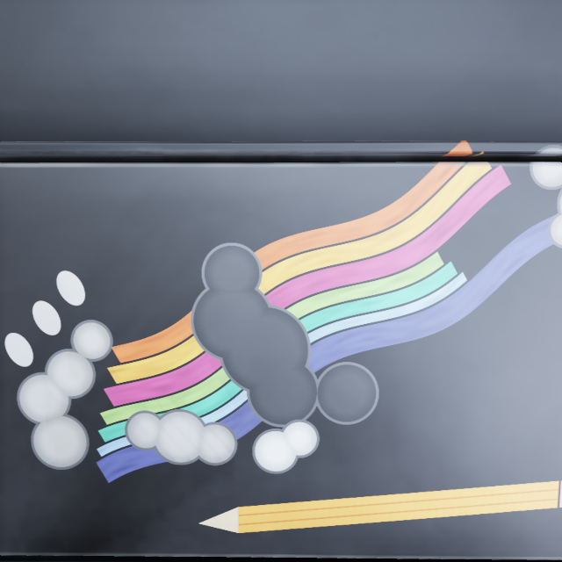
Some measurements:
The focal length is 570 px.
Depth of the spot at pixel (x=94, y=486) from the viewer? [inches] Approx. 5.0 inches.
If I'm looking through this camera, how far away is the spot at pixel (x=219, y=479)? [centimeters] Approx. 12.7 centimeters.
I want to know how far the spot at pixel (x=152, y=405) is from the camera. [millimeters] Approx. 125 millimeters.
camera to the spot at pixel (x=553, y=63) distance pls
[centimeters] Approx. 14.8 centimeters.
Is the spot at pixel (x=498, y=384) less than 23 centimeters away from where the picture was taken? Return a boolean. True
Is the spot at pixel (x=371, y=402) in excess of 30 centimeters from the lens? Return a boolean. False
